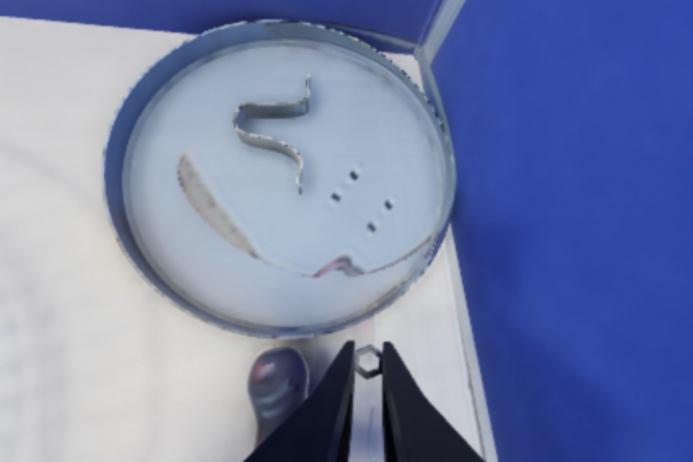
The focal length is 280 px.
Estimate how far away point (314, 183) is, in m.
0.179
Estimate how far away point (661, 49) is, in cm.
7.7
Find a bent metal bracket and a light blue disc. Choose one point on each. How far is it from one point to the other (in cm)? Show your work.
Bent metal bracket: at (239, 119), depth: about 16.8 cm
Light blue disc: at (181, 225), depth: about 15.7 cm
Offset in the image plane: about 7.0 cm
Depth offset = 16.8 - 15.7 = 1.1 cm
Total distance = sqrt(offset in the image plane^2 + depth offset^2) = sqrt(7.0^2 + 1.1^2) = 7.1 cm
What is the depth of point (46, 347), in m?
0.135
